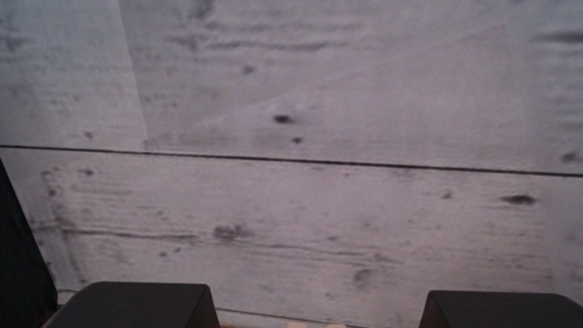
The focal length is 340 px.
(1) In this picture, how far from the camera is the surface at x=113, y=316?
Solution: 4.4 cm
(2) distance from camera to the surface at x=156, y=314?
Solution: 4.4 cm
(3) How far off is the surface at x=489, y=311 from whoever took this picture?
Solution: 4.3 cm
